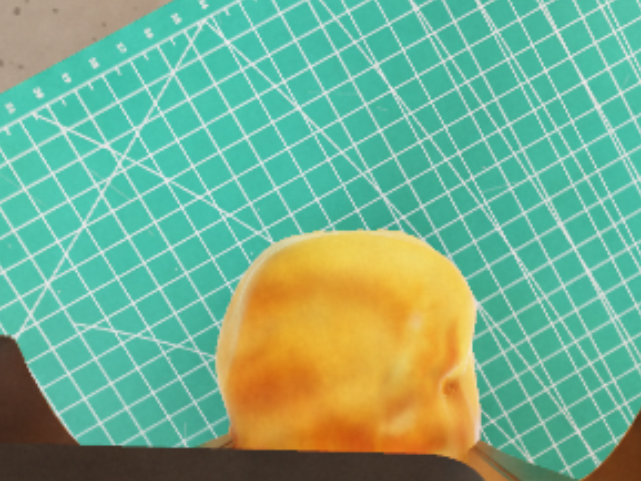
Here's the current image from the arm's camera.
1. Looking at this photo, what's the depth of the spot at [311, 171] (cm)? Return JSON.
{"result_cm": 19.2}
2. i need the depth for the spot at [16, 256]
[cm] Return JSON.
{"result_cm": 20.1}
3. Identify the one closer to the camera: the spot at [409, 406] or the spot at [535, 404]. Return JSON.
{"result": "spot at [409, 406]"}
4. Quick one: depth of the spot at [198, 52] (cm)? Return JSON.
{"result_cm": 18.4}
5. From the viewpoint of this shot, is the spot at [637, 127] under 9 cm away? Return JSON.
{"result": false}
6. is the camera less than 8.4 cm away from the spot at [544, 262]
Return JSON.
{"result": false}
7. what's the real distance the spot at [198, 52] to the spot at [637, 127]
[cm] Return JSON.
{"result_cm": 15.3}
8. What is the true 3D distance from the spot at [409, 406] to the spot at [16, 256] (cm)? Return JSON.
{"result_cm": 14.3}
